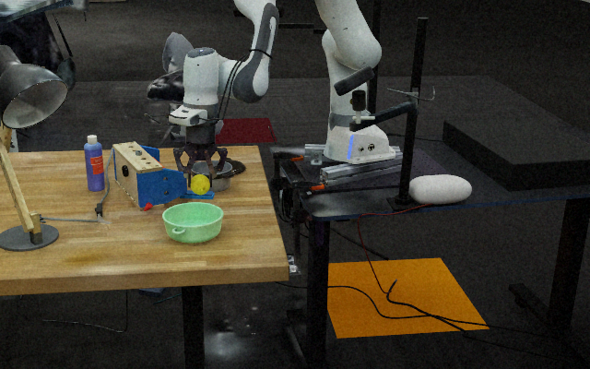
**Question:** Is the desk lamp at (x=38, y=102) further back in the scene than the blue bottle at (x=94, y=173)?
[A] Yes [B] No
**Answer:** [B]

**Question:** From this vantage point, how far off is the light green bowl at (x=206, y=219)?
[A] 12 feet [B] 6 feet
**Answer:** [B]

**Question:** Which one is closer up, point (x=258, y=368) or point (x=273, y=20)?
[A] point (x=273, y=20) [B] point (x=258, y=368)
**Answer:** [A]

**Question:** Seen from the camera, which is farther off, the white rounded capsule at (x=450, y=184) or point (x=269, y=365)?
[A] point (x=269, y=365) [B] the white rounded capsule at (x=450, y=184)
**Answer:** [A]

**Question:** For this image, determine the depth of point (x=99, y=200).
[A] 7 feet [B] 4 feet
**Answer:** [A]

**Question:** What depth would a depth sensor at the camera report for point (x=194, y=124)?
[A] 6 feet [B] 13 feet
**Answer:** [A]

**Question:** Find how much deeper point (x=514, y=299) is than point (x=185, y=75) in this image.
[A] 4 feet [B] 8 feet [C] 6 feet
**Answer:** [A]

